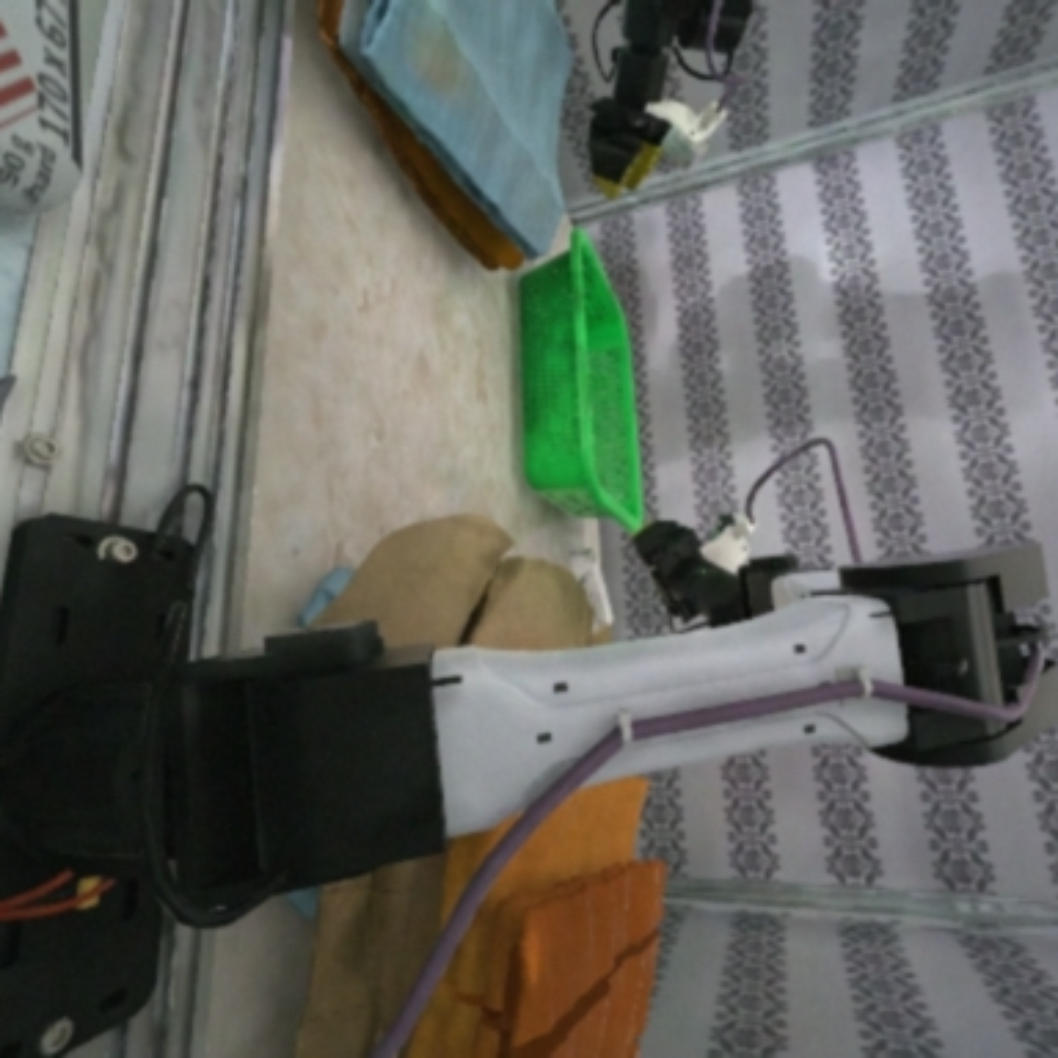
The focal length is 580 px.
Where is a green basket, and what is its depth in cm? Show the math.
Pixel: (560, 467)
Edges: (565, 250), (585, 517)
Apparent size = sqrt((585 - 565)^2 + (517 - 250)^2) = 268 px
True size ≈ 35.1 cm
Distance from the camera = focal length * true size / apparent size = 580 * 35.1 / 268 = 76.0 cm
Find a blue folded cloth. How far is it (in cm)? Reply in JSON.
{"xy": [467, 67], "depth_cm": 46.5}
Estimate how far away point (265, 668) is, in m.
0.204
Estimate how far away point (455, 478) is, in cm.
56.2
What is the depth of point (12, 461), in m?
0.230
